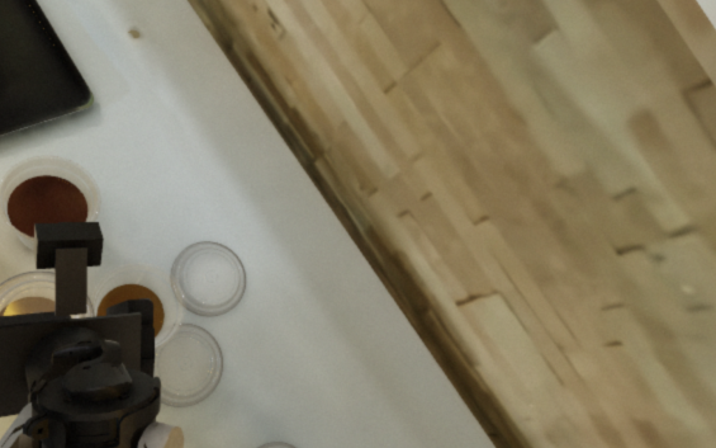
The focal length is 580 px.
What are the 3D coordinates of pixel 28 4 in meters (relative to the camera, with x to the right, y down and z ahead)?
(-0.408, -0.271, 0.706)

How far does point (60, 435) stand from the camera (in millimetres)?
291

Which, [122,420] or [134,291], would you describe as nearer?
[122,420]

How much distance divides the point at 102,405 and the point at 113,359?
44mm

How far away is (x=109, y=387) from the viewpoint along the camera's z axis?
0.31m

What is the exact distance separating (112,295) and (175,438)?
33.3 centimetres

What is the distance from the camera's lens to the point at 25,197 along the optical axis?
0.58 meters

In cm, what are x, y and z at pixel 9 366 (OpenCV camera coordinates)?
(-24.5, 10.0, 40.2)

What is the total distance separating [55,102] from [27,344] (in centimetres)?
38.5

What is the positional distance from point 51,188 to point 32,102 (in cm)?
14.7

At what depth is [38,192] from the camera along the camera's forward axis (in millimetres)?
588

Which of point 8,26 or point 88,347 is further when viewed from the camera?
point 8,26

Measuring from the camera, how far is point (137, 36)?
77.3 centimetres

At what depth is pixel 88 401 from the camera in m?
0.31

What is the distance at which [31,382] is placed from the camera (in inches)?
14.79

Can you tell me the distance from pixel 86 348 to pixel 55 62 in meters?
0.48

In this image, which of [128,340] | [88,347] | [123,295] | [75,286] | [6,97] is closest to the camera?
[88,347]

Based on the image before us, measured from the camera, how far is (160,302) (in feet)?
2.07

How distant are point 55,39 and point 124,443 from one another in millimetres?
582

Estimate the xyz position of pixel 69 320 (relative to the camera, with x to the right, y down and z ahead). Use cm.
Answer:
(-21.3, 7.1, 42.1)

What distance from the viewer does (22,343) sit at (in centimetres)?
40.4

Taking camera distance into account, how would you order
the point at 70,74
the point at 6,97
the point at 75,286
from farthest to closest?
the point at 70,74
the point at 6,97
the point at 75,286

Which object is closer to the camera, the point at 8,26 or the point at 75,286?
the point at 75,286
